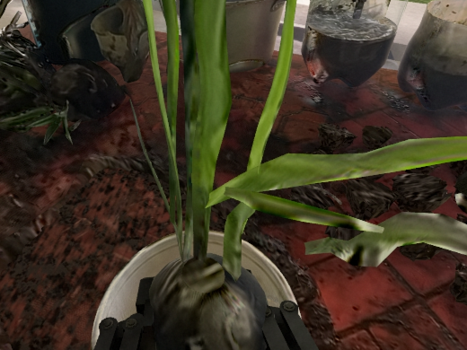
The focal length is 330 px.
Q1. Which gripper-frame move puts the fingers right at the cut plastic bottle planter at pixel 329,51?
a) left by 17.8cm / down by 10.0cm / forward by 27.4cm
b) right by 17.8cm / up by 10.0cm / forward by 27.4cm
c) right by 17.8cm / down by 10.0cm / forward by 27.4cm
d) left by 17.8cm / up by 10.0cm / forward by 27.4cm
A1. b)

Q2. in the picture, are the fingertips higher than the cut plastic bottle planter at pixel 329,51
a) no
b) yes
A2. a)

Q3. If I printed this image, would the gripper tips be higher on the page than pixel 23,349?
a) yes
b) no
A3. a)

